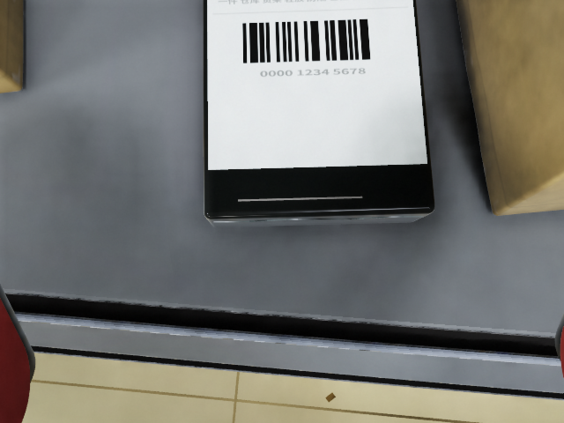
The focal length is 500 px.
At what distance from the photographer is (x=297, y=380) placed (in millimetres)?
784

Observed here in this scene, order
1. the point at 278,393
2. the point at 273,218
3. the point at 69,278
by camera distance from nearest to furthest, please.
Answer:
1. the point at 273,218
2. the point at 69,278
3. the point at 278,393

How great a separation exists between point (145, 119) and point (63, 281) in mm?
72

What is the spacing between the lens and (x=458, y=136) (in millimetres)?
201

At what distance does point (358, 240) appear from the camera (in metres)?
0.193

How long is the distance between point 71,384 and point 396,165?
77.9 cm

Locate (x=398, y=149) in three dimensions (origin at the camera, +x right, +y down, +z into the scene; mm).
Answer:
(40, -21, 172)

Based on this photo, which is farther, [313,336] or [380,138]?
[313,336]

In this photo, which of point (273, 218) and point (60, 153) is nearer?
point (273, 218)

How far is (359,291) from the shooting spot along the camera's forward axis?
0.188m

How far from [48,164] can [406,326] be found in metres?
0.155

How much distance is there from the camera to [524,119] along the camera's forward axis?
16.0cm

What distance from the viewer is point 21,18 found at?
0.704ft

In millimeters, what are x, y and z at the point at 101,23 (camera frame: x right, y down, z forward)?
(-78, -81, 217)

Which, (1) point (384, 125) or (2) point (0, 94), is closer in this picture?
(1) point (384, 125)

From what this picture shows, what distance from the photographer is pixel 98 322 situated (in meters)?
0.190

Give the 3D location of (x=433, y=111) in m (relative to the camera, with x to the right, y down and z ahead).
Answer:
(0.061, -0.040, 0.204)

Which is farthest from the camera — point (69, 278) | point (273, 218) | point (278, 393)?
point (278, 393)

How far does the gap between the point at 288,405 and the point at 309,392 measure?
0.125 feet

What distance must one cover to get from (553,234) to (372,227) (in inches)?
2.69

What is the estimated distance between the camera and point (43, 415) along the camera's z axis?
2.581 feet

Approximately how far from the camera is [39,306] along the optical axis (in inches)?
7.87
